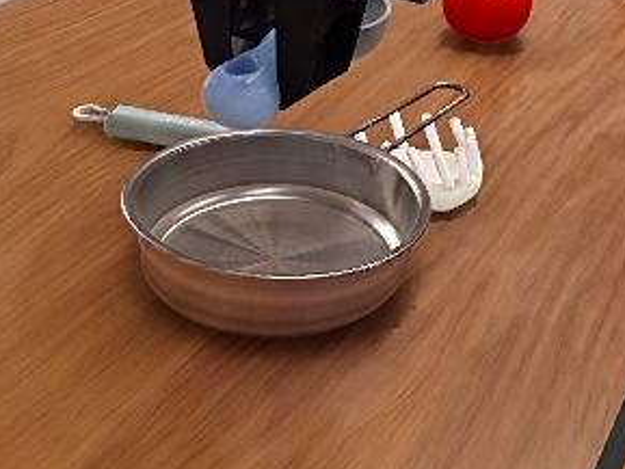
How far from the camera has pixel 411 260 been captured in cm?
33.1

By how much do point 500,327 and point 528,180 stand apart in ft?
0.32

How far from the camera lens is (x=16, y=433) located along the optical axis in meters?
0.26

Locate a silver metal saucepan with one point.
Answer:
[219,204]

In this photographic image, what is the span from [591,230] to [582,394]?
0.299 feet

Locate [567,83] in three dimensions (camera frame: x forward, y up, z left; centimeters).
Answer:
(46.2, 7.2, -12.1)

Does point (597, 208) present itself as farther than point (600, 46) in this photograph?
No

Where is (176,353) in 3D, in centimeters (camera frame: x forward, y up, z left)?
(28.7, -3.5, 4.0)

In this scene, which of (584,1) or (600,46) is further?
(584,1)

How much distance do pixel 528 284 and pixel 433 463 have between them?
0.09 meters

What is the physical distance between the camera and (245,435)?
0.26m

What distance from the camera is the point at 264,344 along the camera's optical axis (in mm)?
291

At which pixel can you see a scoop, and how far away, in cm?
(223, 94), 27.4 cm

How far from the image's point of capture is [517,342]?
295mm

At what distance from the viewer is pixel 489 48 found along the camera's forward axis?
19.56 inches

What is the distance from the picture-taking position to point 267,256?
1.075 ft

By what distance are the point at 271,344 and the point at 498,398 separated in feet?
0.22

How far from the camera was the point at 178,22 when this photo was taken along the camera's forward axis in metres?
0.52

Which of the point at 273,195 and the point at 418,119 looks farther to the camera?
the point at 418,119
